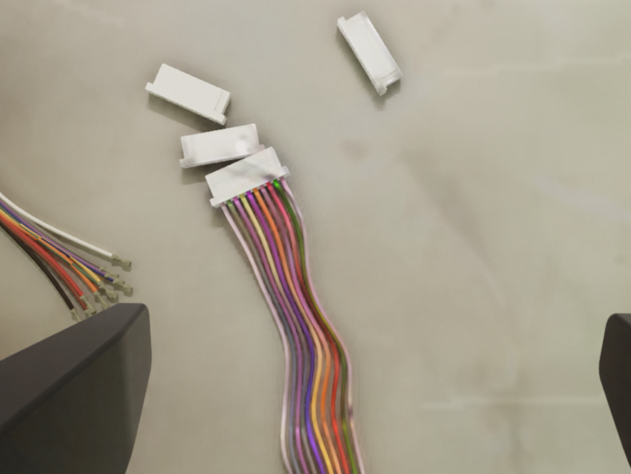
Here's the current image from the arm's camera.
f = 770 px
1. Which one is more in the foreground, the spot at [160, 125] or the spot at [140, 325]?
Of the spot at [160, 125] and the spot at [140, 325], the lower depth value goes to the spot at [140, 325].
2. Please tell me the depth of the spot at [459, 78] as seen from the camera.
The range from the camera to the spot at [459, 78] is 22.0 centimetres.
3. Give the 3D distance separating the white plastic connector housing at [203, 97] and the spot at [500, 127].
The spot at [500, 127] lies at a distance from the white plastic connector housing at [203, 97] of about 8.5 centimetres.
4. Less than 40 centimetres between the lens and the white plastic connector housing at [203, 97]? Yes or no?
Yes.
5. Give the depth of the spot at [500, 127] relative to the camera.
The z-distance from the camera to the spot at [500, 127] is 22.0 centimetres.
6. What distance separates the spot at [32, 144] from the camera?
The spot at [32, 144] is at a depth of 22.0 centimetres.
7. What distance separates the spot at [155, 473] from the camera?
The depth of the spot at [155, 473] is 21.8 centimetres.
